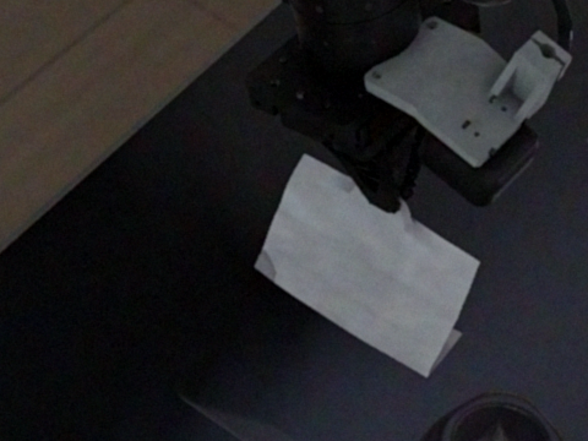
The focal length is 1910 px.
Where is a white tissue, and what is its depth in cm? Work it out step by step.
Pixel: (377, 273)
Edge pixels: (279, 207), (457, 314)
Size in pixels = sqrt((457 - 279)**2 + (314 - 207)**2) = 208 px
Physical size ~ 11.3 cm
Depth = focal length * physical size / size in pixels = 1910 * 11.3 / 208 = 103.8 cm
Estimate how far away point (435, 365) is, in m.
1.002
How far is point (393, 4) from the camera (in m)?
0.849
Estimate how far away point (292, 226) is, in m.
1.009
